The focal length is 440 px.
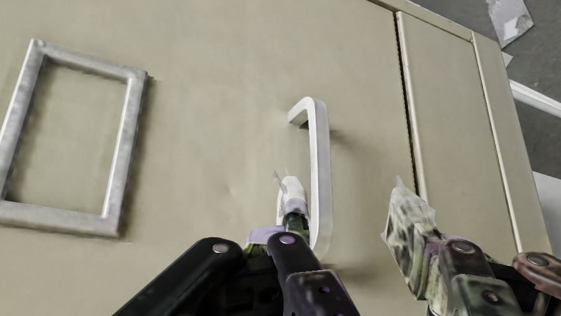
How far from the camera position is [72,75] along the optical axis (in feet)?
0.706

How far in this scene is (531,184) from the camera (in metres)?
0.353

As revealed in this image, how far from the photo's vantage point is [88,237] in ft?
0.623

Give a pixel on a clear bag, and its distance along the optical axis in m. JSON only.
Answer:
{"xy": [506, 8], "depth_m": 1.570}

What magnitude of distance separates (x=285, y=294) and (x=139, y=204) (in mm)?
122

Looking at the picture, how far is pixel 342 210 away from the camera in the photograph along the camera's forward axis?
0.852ft

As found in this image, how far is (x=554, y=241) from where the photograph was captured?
0.537 m

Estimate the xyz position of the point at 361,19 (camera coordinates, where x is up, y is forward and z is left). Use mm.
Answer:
(106, 340, -62)

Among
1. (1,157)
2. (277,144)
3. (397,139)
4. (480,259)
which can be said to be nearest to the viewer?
(480,259)

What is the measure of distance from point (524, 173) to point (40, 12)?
352mm

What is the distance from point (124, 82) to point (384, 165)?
0.547ft

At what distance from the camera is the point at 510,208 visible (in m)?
0.330

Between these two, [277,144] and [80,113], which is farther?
[277,144]

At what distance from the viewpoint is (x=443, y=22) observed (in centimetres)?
38.9

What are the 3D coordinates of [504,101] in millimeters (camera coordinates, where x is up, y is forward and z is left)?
(48, 383, -193)

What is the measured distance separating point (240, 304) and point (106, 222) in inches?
3.86

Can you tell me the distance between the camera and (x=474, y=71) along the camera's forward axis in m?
0.384

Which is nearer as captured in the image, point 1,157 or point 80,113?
point 1,157
